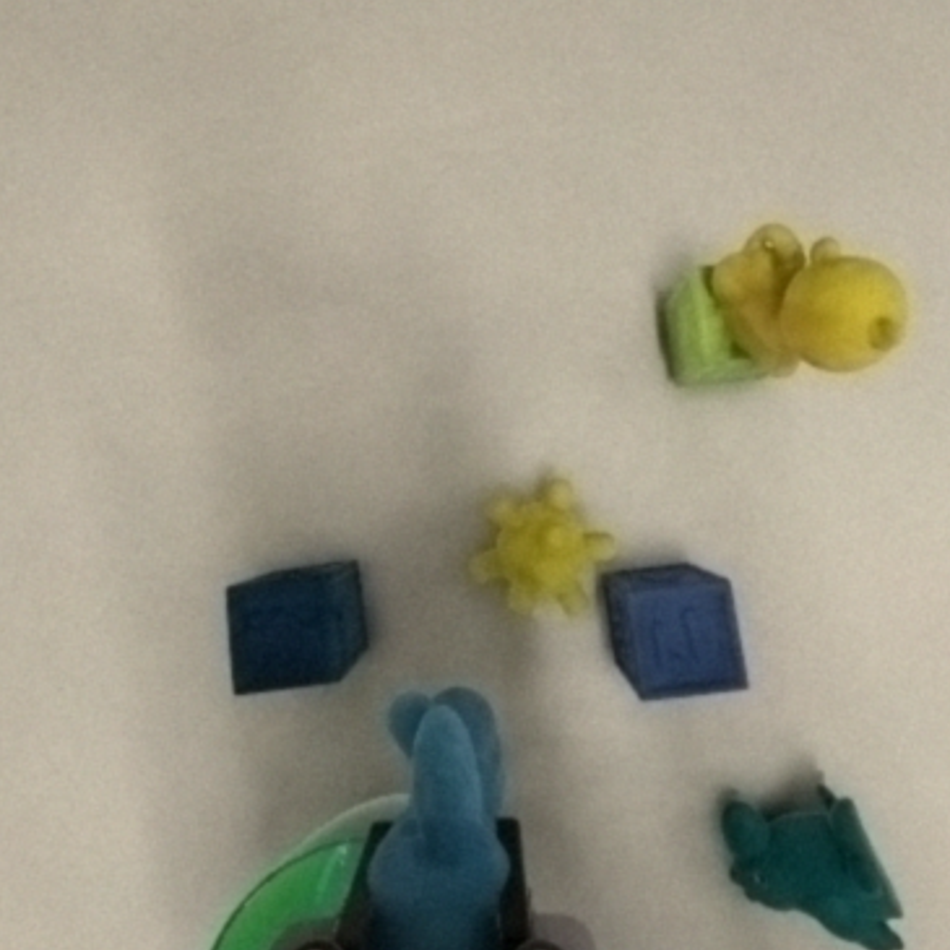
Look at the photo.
Question: Operator question: is the yellow toy animal to the gripper's left in this view?
Answer: No

Question: Which way is the light green block seen at 724,357 from the fingertips, left or right, and how far? Measure in cm. Roughly is fine. Positive means right.
Answer: 13

Question: You're looking through the wrist camera. How would you move to aim straight at the teal toy seen at 826,862? Measure in cm. Roughly is fine. Use signs: + is right and up.
Answer: (18, -9)

Question: how far ahead along the gripper direction is the yellow microbe shaped toy seen at 550,563
Measure in cm. Roughly is fine.
Answer: 11

Question: Need to align with the yellow microbe shaped toy seen at 550,563: what's my horizontal and vertical correction? Measure in cm. Roughly is fine. Use signs: + is right and up.
Answer: (4, 6)

